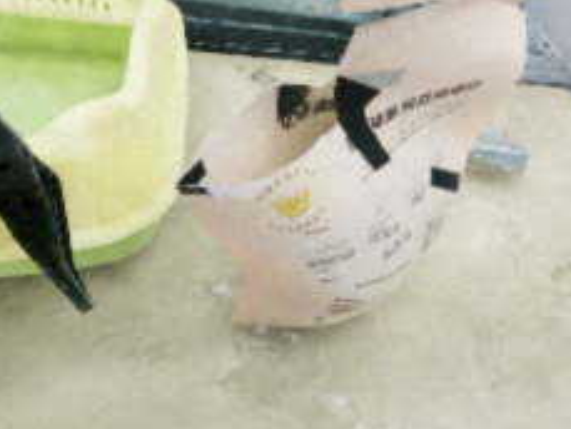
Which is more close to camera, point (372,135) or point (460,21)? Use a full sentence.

Between point (372,135) and point (460,21), the one closer to the camera is point (460,21).

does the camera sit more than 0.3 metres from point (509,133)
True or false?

true

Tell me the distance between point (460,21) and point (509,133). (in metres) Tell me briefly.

Straight-line distance, point (460,21) to point (509,133): 0.448 metres.

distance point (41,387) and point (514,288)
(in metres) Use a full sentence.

The estimated distance from point (514,288) to point (41,387) is 0.433 metres.

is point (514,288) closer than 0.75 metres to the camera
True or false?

true

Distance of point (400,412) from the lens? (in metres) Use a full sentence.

The camera depth at point (400,412) is 0.347 metres.

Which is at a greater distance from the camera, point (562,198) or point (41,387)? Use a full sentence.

Looking at point (562,198) and point (41,387), the one further back is point (562,198).

